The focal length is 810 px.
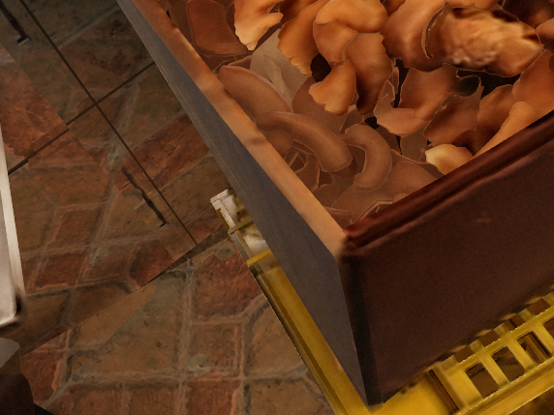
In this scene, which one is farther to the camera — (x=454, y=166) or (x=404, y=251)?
(x=454, y=166)

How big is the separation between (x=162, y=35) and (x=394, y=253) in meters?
0.142

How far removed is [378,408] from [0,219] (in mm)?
226

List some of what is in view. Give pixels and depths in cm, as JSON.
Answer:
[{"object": "loose fried rind", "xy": [480, 38], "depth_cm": 38.0}, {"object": "brown tray", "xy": [507, 219], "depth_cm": 33.1}]

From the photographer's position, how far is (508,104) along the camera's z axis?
0.386 m

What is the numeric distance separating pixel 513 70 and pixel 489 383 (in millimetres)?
203

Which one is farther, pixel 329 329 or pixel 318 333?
pixel 318 333

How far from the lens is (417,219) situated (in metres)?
0.289

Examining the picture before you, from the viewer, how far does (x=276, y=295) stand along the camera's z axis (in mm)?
484

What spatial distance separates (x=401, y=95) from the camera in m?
0.412

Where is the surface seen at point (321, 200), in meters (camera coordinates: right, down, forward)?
(0.024, -0.004, 0.434)

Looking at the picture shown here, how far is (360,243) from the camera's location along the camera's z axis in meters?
0.287

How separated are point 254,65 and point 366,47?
7.6 centimetres

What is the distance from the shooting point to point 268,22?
0.384 m

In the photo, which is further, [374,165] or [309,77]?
[309,77]

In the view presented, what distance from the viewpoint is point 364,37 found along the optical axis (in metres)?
0.383

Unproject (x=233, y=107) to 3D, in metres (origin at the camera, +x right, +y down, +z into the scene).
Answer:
(-0.017, -0.040, 0.327)

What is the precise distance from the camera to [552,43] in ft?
1.310
